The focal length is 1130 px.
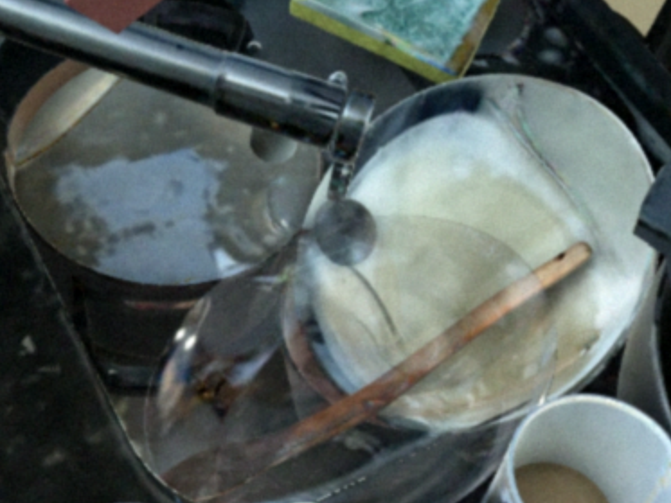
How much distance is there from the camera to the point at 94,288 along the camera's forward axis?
0.68 meters

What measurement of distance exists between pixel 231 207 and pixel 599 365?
259mm

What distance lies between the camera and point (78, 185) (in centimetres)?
72.1

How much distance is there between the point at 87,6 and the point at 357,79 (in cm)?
52.8

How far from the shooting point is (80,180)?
28.46 inches

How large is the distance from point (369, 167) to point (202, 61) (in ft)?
1.13

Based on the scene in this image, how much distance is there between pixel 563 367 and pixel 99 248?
290mm

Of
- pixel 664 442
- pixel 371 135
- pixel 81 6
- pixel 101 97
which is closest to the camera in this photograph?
pixel 81 6

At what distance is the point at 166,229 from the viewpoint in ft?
2.32

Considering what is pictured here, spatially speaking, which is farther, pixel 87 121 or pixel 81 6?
pixel 87 121

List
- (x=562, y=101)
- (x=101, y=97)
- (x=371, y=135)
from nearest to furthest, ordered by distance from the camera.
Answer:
(x=562, y=101) → (x=371, y=135) → (x=101, y=97)

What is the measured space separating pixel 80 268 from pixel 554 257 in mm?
279

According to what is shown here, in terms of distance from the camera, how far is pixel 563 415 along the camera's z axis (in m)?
0.51

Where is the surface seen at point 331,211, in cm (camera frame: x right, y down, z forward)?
(-0.2, -2.5, 70.4)

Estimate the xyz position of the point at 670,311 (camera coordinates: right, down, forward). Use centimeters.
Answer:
(18.9, 3.4, 63.4)

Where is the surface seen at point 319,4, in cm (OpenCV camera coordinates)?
(-1.1, -16.1, 74.2)

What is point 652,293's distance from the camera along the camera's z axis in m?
0.54

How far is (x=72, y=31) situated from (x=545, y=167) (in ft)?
1.25

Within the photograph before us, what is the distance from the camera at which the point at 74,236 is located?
702 millimetres

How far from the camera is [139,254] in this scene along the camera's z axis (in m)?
0.70

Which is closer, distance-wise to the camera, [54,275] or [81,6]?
[81,6]

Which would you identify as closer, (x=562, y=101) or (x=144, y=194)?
(x=562, y=101)

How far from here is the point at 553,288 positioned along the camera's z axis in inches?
26.24
